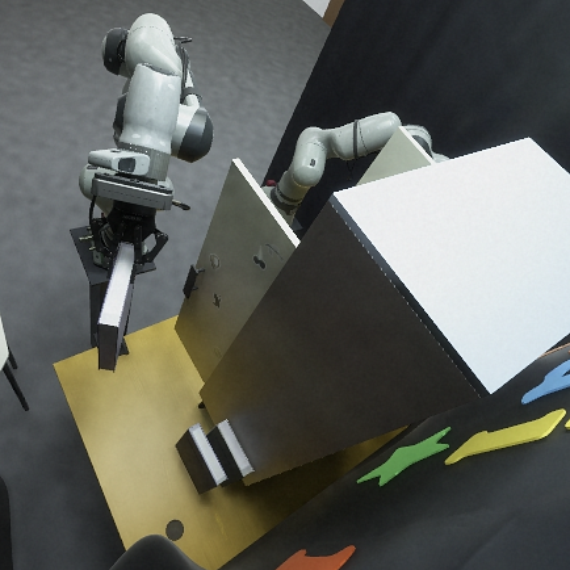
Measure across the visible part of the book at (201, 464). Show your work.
Physical size ≈ 16.5 cm
Edges: (185, 432), (213, 487)
Size in the image = √((213 - 185)² + (487 - 432)²) = 62 px
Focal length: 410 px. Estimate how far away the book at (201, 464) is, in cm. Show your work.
Distance from the camera = focal length × physical size / size in the image = 410 × 16.5 / 62 = 109.1 cm
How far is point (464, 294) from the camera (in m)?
0.54
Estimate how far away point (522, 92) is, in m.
1.45
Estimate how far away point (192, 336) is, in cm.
129.9
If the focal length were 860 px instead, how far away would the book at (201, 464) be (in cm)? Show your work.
Distance from the camera = focal length × physical size / size in the image = 860 × 16.5 / 62 = 228.9 cm
